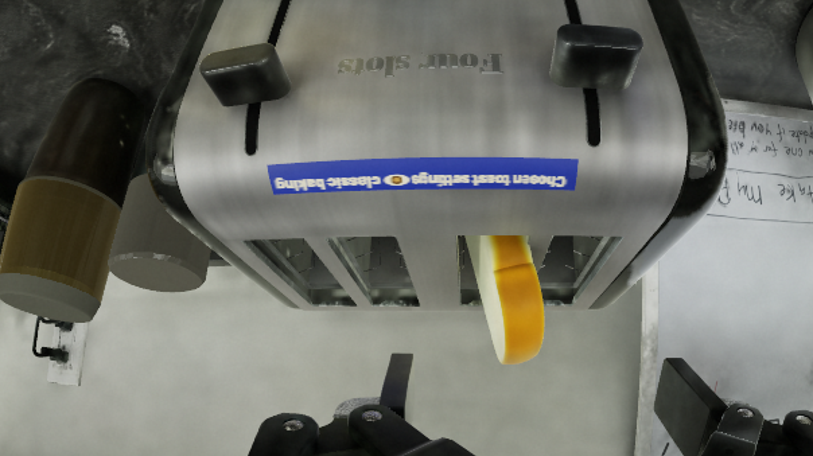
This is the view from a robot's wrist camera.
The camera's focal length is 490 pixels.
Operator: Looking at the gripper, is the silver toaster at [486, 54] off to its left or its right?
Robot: From what I can see, left.
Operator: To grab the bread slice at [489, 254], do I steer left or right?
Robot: Left, as far as I can tell.
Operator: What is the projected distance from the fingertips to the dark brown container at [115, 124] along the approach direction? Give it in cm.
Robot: That'd be 21.0 centimeters.
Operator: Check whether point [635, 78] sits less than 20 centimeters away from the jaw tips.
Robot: yes
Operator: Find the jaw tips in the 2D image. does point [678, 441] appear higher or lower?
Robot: Point [678, 441] is lower in the 2D image.
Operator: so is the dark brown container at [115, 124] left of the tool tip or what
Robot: yes
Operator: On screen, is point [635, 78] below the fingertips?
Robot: No.
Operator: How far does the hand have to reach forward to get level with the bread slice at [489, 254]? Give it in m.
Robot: The bread slice at [489, 254] is 0.082 meters ahead.
